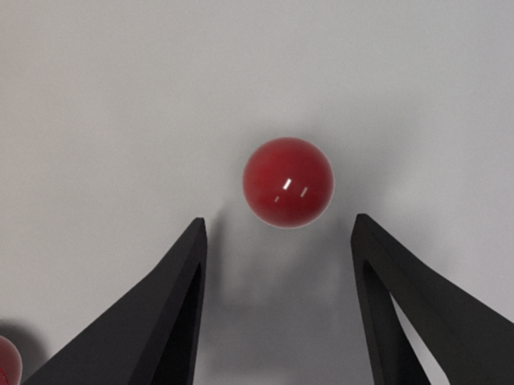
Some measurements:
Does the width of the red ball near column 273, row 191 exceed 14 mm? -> yes
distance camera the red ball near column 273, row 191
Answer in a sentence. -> The red ball near column 273, row 191 sits 116 mm from the camera.
